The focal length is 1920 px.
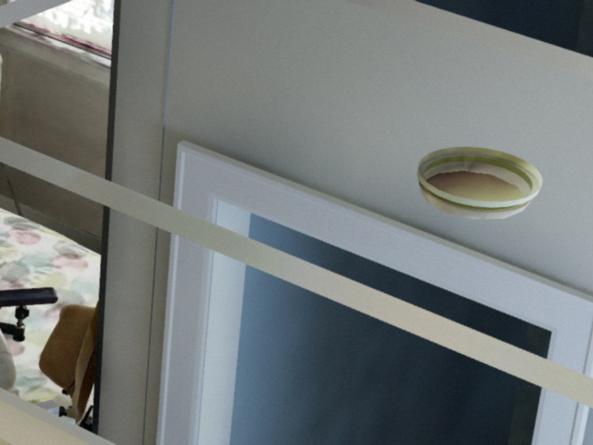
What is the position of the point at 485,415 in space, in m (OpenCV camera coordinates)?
(0.547, 0.558, 5.570)

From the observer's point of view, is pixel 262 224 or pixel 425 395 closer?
pixel 262 224

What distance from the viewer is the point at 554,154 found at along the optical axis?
10.407ft

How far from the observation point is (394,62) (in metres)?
3.292

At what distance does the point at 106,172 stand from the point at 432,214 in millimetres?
739

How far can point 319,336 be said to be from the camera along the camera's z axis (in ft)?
14.739

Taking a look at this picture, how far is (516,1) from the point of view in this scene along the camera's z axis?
479.8 centimetres

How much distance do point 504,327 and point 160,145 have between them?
6.709 feet

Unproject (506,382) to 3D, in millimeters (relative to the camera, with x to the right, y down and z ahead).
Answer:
(616, 467, 5628)

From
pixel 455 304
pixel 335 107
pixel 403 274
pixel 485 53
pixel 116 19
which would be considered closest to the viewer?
pixel 485 53

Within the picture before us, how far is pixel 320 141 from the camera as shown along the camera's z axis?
11.286 ft

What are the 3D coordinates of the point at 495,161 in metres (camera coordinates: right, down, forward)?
(0.281, -0.087, 2.721)

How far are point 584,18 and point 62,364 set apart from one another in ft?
6.286

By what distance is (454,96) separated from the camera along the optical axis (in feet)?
10.647

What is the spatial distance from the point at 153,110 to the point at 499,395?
2.271 meters

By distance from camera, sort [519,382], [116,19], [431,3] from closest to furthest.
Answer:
[116,19], [431,3], [519,382]

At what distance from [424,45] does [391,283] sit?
1.555m

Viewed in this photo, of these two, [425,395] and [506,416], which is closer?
[425,395]

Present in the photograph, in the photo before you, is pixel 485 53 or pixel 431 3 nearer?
pixel 485 53

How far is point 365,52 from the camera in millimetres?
3319

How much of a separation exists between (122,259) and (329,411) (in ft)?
3.368

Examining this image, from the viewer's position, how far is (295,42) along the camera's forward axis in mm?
3397

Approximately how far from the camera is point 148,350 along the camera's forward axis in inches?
152.17
